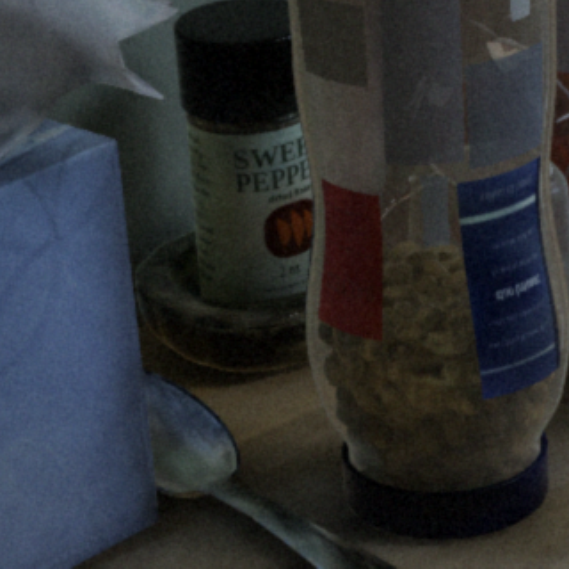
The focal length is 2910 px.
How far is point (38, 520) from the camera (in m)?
0.888
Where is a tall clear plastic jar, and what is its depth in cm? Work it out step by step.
Location: (404, 288)
Edge pixels: (313, 213), (550, 202)
Span in the image = √((550 - 313)² + (213 - 202)²) = 237 px
Real span ≈ 7.2 cm
Distance = focal length × real span / span in the image = 2910 × 7.2 / 237 = 88.4 cm
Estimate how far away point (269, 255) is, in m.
1.020
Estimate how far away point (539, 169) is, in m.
0.872
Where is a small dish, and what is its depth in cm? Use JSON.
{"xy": [169, 281], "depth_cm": 103.7}
